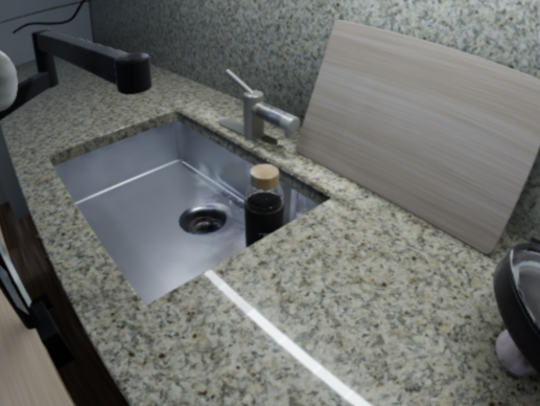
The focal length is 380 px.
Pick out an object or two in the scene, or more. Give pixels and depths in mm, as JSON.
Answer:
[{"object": "cutting board", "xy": [404, 104], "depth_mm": 633}]

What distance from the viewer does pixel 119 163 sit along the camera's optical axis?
991 mm

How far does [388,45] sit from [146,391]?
2.203ft

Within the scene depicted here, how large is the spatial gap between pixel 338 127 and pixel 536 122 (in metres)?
0.377

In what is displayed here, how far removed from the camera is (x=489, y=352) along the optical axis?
0.410m

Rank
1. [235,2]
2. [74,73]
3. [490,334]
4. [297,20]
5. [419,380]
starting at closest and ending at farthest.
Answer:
[419,380] → [490,334] → [297,20] → [235,2] → [74,73]

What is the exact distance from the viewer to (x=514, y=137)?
50.4cm

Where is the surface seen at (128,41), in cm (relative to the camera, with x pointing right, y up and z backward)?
(-64.3, 72.4, -153.3)

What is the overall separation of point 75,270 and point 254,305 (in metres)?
0.281

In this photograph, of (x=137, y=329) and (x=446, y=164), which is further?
(x=446, y=164)

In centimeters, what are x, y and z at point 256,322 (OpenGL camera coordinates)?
(-1.8, -15.1, -46.4)

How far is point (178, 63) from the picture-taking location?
1.273 metres

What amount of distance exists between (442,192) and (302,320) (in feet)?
1.087

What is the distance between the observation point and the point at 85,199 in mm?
957

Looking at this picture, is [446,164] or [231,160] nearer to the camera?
[446,164]

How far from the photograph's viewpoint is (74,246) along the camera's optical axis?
1.862ft

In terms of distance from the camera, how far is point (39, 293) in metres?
1.604

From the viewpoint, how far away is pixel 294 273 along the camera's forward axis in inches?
21.04
